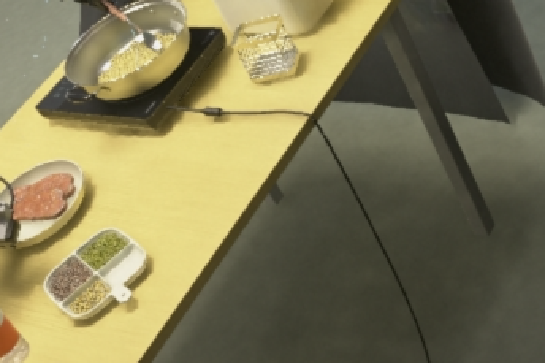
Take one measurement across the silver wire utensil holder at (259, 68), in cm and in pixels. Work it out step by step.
True span: about 12.7 cm
Edge pixels: (250, 20), (280, 77)
Span in pixels = sqrt((280 - 250)^2 + (77 - 20)^2) = 64 px
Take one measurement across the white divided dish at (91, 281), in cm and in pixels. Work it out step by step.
True span: about 16.4 cm
Edge pixels: (62, 309), (137, 243)
Span in pixels = sqrt((137 - 62)^2 + (309 - 243)^2) = 100 px
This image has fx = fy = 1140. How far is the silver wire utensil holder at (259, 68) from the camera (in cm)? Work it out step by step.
Depth = focal length * true span / span in pixels = 1140 * 12.7 / 64 = 226.2 cm
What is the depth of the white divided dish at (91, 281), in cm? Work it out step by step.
Depth = focal length * true span / span in pixels = 1140 * 16.4 / 100 = 187.0 cm
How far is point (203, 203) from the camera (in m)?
2.000
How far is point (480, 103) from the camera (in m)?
3.008
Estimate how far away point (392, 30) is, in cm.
236.6
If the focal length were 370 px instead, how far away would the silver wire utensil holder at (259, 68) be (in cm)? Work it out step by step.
Depth = focal length * true span / span in pixels = 370 * 12.7 / 64 = 73.4 cm
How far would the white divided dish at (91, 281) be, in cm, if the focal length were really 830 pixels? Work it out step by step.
Depth = focal length * true span / span in pixels = 830 * 16.4 / 100 = 136.1 cm
